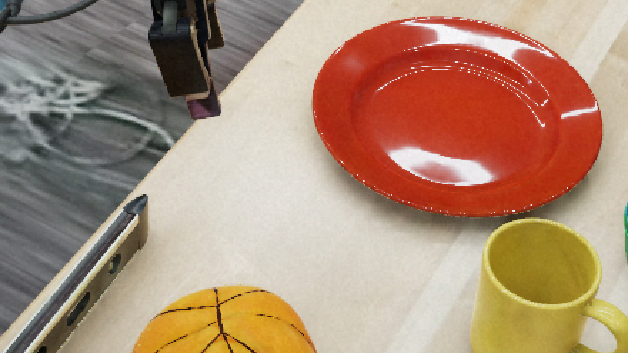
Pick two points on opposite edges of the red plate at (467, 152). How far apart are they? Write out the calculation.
Actual size: about 25.7 cm
Opposite edges: (312, 96), (602, 137)
Apparent size = sqrt((602 - 312)^2 + (137 - 96)^2) = 293 px
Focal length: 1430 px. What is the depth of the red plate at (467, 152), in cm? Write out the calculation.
Distance = focal length * actual size / apparent size = 1430 * 25.7 / 293 = 125.4 cm
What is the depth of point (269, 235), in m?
1.187
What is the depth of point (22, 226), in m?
2.437
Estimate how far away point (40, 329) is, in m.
1.053
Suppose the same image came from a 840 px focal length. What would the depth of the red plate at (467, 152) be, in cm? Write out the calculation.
Distance = focal length * actual size / apparent size = 840 * 25.7 / 293 = 73.7 cm
